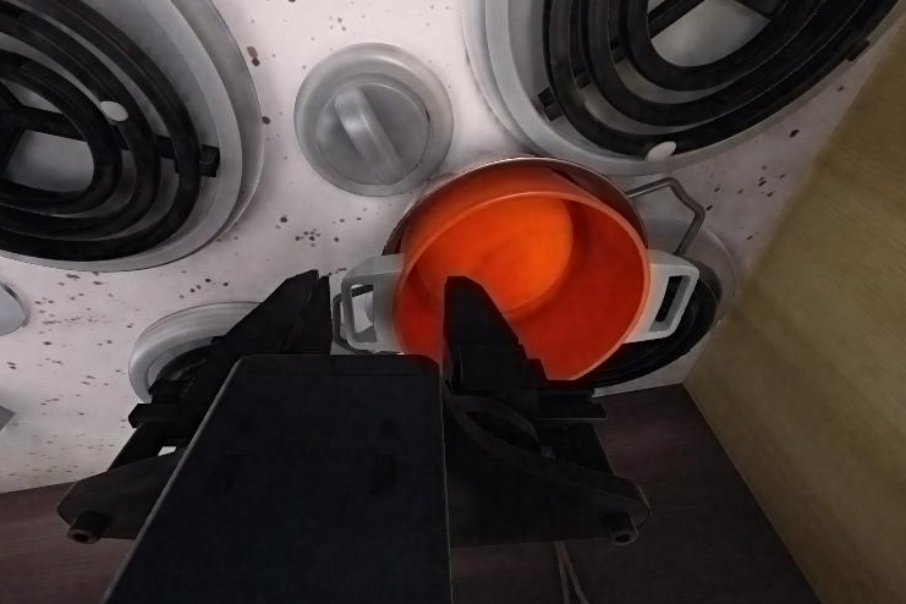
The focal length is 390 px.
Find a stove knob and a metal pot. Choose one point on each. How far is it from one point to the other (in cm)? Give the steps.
Stove knob: at (384, 138), depth: about 12.2 cm
Metal pot: at (602, 185), depth: about 12.5 cm
Gap in the image plane: about 7.1 cm
Depth gap = 12.5 - 12.2 = 0.3 cm
Straight-line distance = sqrt(gap in the image plane^2 + depth gap^2) = sqrt(7.1^2 + 0.3^2) = 7.1 cm
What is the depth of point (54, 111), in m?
0.117
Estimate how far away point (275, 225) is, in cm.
16.1
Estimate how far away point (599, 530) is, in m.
0.069
